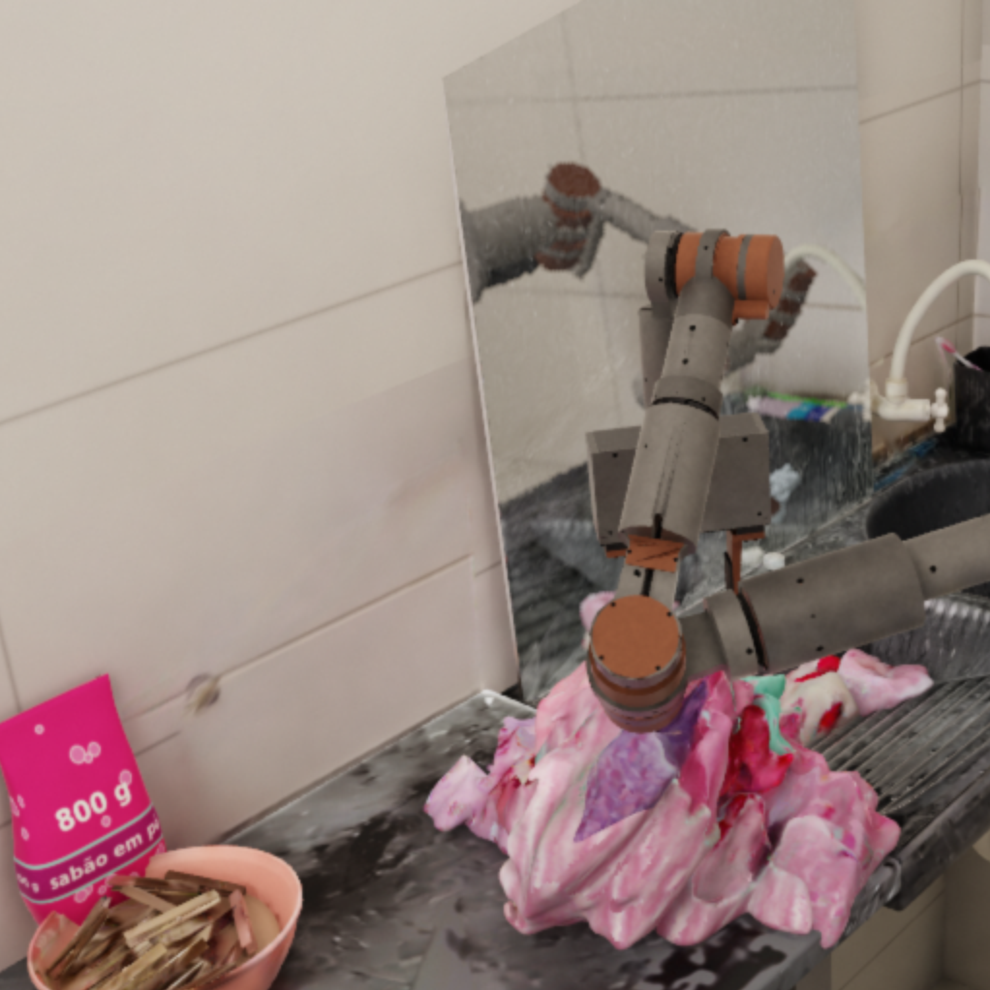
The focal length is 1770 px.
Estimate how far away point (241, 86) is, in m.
1.442
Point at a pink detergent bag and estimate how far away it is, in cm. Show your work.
Pixel: (88, 770)
Opposite edges: (36, 705), (104, 896)
Apparent size = √((104 - 36)² + (896 - 705)²) = 203 px
Real size ≈ 16.9 cm
Distance = focal length · real size / apparent size = 1770 · 16.9 / 203 = 147.4 cm
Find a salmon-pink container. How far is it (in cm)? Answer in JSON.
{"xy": [270, 874], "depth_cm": 146.7}
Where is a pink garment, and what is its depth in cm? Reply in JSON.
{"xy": [835, 834], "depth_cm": 152.1}
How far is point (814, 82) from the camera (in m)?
2.058
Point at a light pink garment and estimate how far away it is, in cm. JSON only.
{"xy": [870, 690], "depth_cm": 200.8}
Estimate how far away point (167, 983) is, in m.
1.371
